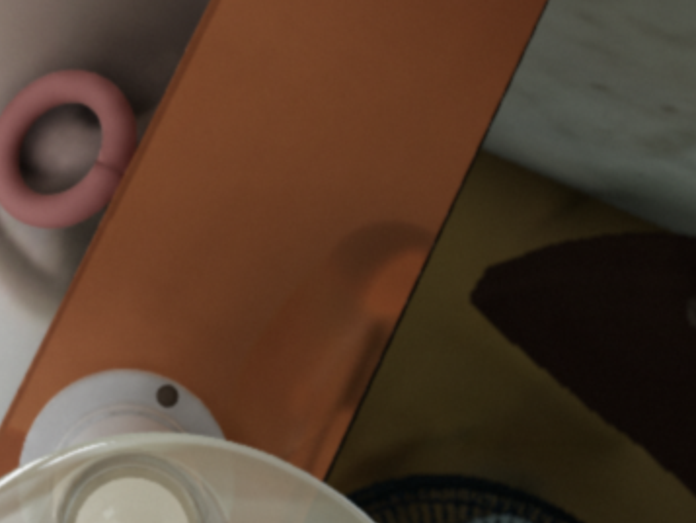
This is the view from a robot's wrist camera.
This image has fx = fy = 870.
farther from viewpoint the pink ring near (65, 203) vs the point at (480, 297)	the pink ring near (65, 203)
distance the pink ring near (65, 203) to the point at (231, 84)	9.2 centimeters
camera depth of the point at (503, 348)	24.3 centimeters
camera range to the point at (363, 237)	23.1 centimeters
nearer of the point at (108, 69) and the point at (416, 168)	the point at (416, 168)
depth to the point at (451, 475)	23.8 centimeters
